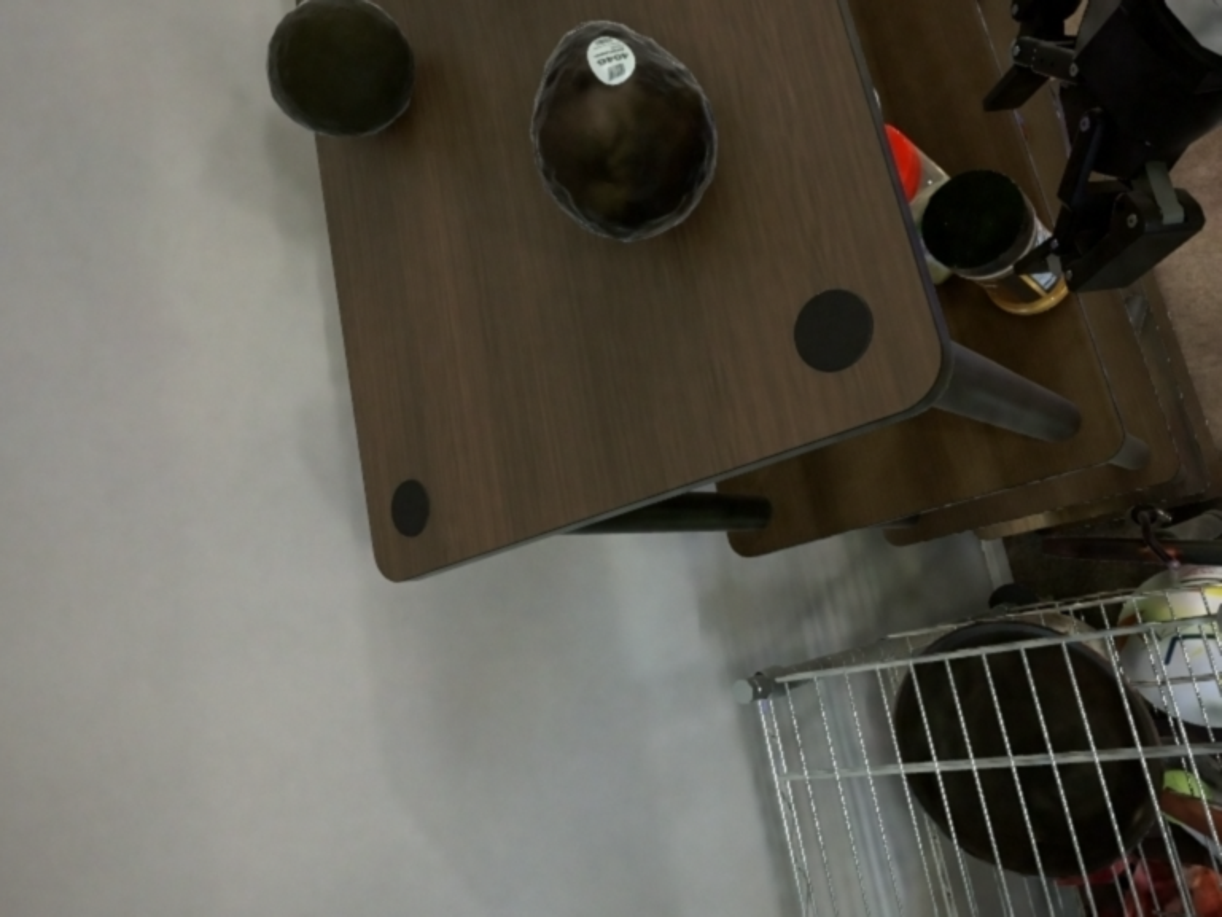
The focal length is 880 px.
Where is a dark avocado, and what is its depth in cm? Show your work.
Location: (634, 166)
Endpoints: (544, 73), (698, 200)
Span in pixels = √((698 - 544)² + (200 - 73)²) = 200 px
Real span ≈ 6.8 cm
Distance = focal length · real span / span in pixels = 880 · 6.8 / 200 = 29.9 cm
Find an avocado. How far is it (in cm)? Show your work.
Location: (347, 61)
Endpoints: (266, 68), (415, 68)
Span in pixels = 415 - 266 = 149 px
Real span ≈ 7.0 cm
Distance = focal length · real span / span in pixels = 880 · 7.0 / 149 = 41.3 cm
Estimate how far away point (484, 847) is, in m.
0.589
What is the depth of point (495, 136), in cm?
41.0
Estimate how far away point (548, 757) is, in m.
0.654
